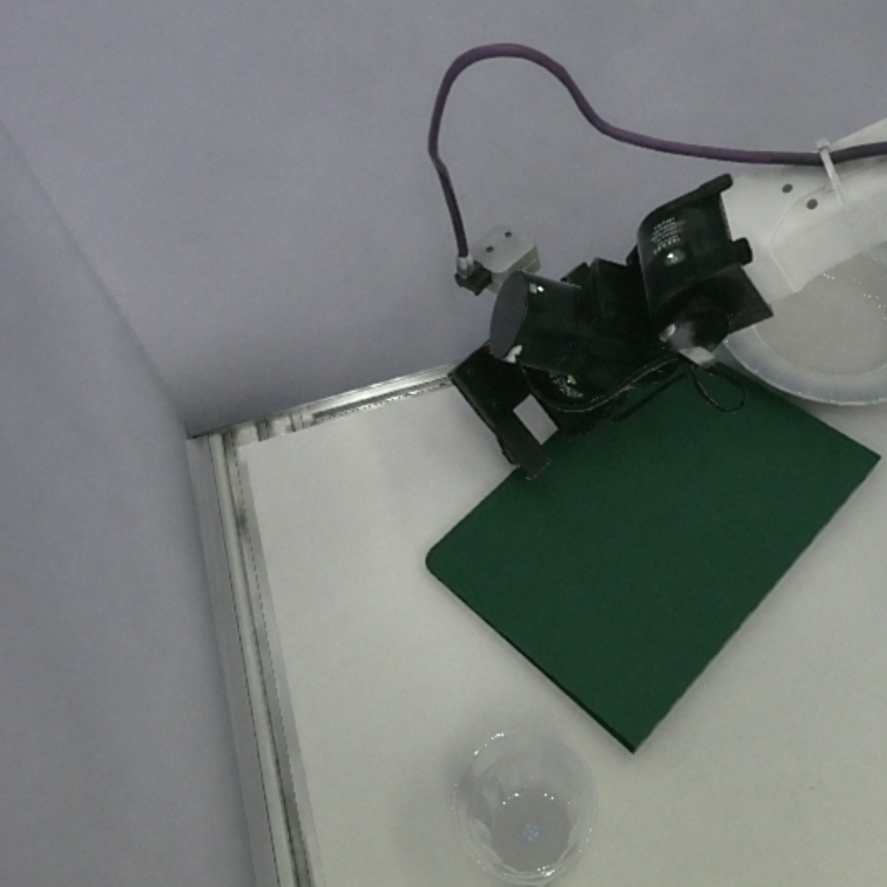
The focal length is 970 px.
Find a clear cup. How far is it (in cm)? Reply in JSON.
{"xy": [529, 773], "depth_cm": 62.3}
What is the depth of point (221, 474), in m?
0.811
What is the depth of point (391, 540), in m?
0.757
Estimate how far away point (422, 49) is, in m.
0.648
